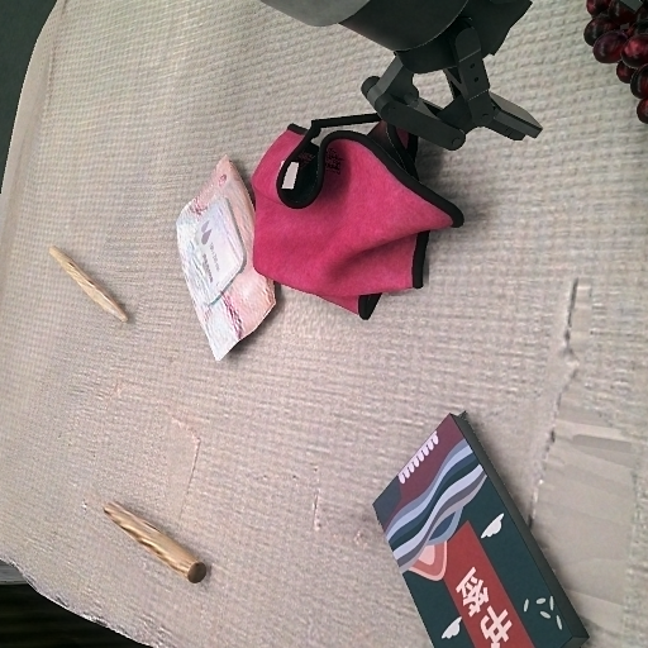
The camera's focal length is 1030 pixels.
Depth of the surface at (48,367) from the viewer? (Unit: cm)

Close to 119.9 centimetres.

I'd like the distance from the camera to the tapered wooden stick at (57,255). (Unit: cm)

Approximately 119.9 centimetres.

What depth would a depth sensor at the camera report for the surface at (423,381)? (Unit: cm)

71.0 centimetres from the camera.

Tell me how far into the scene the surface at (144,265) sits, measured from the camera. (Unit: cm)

105.8 centimetres.

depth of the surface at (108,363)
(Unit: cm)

108.4 centimetres from the camera.

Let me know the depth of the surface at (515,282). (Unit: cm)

Somewhere near 66.0 centimetres.

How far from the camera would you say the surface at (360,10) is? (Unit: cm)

I'd say 44.3 centimetres.

